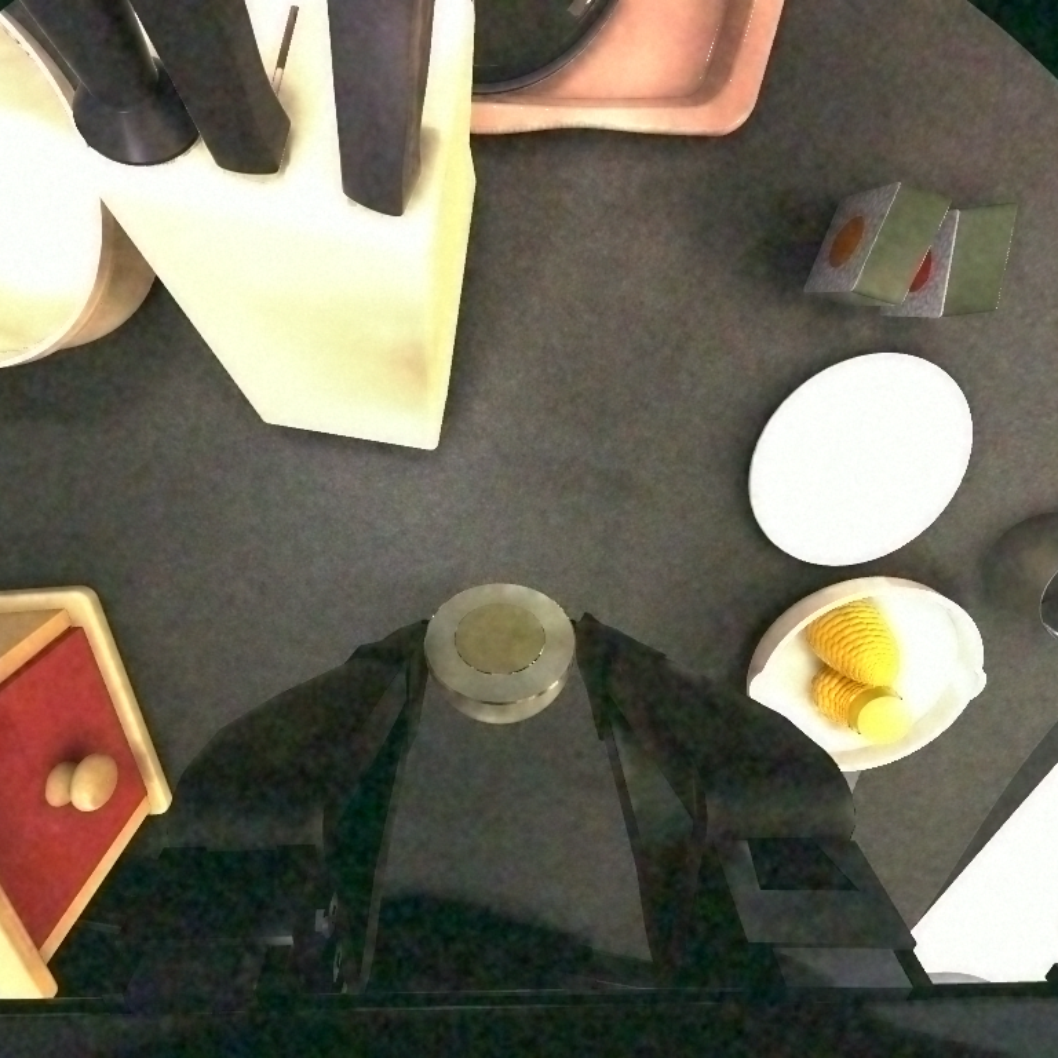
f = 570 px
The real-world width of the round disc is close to 3.7 centimetres.
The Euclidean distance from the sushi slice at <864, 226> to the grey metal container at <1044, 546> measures 18.1 centimetres.
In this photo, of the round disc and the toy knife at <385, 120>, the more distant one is the round disc.
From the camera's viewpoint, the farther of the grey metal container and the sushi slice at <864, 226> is the grey metal container.
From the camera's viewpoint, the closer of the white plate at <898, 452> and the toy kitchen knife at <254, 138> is the toy kitchen knife.
